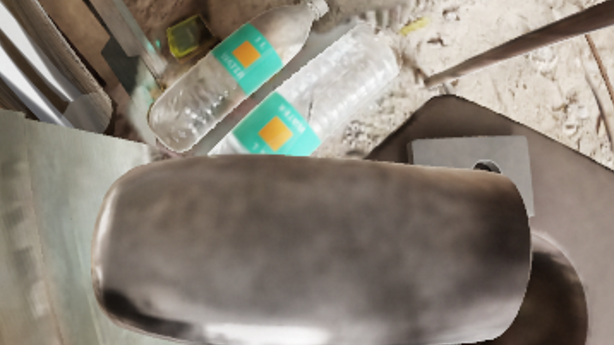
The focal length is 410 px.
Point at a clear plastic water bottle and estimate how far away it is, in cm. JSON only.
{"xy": [362, 66], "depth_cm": 41.2}
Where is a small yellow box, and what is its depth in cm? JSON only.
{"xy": [184, 42], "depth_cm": 43.6}
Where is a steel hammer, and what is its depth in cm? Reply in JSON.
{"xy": [427, 265], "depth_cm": 6.0}
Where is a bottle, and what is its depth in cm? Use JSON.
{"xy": [206, 86], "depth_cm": 39.1}
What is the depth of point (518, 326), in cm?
16.6
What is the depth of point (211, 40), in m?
0.44
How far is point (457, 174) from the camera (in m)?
0.07
